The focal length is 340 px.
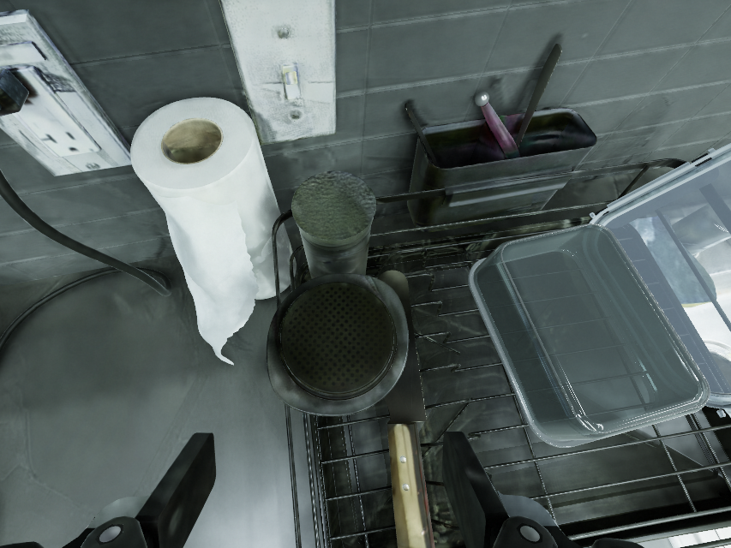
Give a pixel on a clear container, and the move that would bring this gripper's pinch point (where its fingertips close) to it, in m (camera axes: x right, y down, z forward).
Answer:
(545, 336), offset (0.155, -0.016, 0.137)

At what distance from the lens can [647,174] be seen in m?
0.497

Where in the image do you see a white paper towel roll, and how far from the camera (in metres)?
(219, 154), 0.212 metres

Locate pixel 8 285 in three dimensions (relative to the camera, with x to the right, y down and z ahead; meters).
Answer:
(-0.425, 0.014, 0.373)

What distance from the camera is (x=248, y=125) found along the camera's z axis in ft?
0.729

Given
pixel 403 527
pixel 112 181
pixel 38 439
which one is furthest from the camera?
pixel 38 439

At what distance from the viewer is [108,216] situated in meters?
0.315

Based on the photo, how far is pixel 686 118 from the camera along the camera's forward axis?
410mm

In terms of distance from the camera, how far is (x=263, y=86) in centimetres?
23.2

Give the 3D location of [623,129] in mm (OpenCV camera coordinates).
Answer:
(287, -162, 399)

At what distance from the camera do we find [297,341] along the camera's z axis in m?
0.194

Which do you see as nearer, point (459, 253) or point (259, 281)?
point (259, 281)

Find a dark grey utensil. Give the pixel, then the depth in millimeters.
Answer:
(548, 68), 283 millimeters

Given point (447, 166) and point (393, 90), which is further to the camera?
point (447, 166)

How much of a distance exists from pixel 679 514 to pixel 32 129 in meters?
0.572

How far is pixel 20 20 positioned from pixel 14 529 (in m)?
0.408

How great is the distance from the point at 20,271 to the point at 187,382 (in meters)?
0.234

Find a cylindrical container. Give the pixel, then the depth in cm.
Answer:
(339, 225), 21.9 cm

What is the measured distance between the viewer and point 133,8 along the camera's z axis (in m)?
0.178

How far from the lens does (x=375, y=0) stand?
0.209 m

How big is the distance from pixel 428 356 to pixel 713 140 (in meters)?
0.480
